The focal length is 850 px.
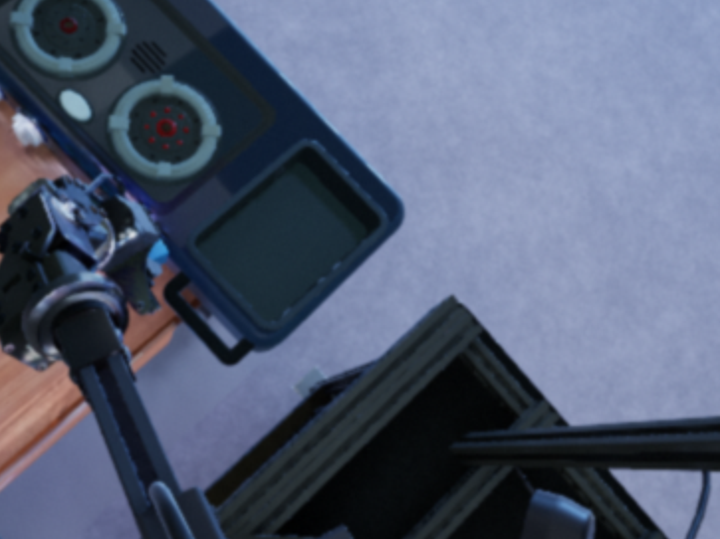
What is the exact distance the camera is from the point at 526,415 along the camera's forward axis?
0.75 m

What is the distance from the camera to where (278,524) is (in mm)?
661

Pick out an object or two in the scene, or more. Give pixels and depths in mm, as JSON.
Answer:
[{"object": "black toy stove", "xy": [240, 123], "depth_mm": 689}]

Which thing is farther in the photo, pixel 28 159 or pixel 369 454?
pixel 369 454

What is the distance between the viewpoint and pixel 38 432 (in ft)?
2.09

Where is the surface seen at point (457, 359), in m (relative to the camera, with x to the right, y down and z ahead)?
(0.087, 0.081, 0.772)

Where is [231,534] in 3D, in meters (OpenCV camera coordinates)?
(-0.099, 0.202, 0.650)

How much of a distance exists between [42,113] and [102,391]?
36.2 centimetres

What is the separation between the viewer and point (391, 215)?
0.70 meters

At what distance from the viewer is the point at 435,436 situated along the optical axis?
0.75 m

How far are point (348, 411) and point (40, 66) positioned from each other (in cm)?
36.8

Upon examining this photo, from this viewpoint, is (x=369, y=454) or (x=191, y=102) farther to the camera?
(x=369, y=454)

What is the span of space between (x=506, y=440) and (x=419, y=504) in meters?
0.11

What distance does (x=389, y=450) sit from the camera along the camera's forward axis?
738mm

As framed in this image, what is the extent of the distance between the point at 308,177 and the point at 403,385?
0.637ft

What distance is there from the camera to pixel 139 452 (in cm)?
34.2

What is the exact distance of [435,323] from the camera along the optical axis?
29.02 inches

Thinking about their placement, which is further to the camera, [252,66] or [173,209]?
[252,66]
